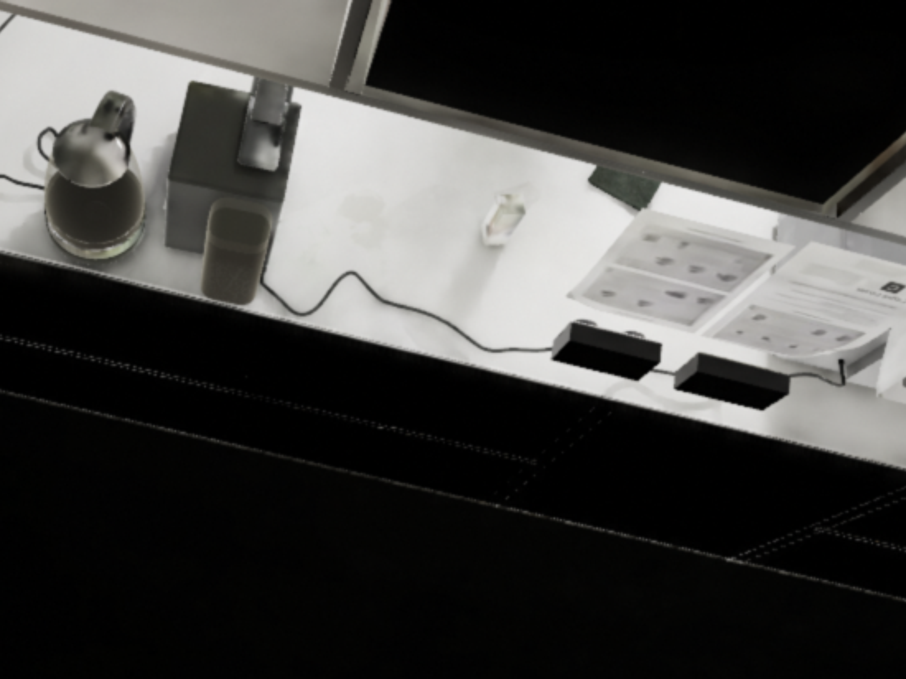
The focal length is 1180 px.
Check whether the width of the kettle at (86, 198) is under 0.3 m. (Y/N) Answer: Y
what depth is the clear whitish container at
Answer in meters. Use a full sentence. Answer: The distance between the lens and the clear whitish container is 2.0 m.
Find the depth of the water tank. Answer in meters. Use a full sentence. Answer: The camera is separated from the water tank by 1.8 m.
